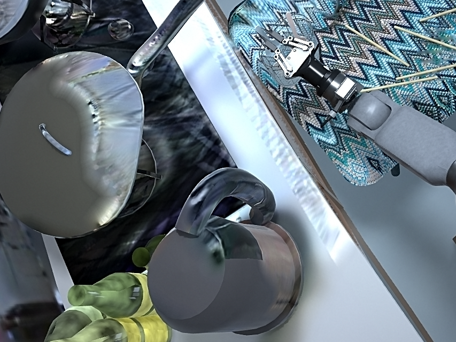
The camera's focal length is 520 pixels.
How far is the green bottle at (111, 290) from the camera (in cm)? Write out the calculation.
True span ≈ 6.7 cm
Edge pixels: (110, 274), (113, 317)
Span in pixels = √((113 - 110)² + (317 - 274)²) = 43 px
Depth = focal length · true span / span in pixels = 520 · 6.7 / 43 = 81.0 cm
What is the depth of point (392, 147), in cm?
97.0
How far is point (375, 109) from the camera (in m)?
1.040
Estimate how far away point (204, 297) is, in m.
0.664
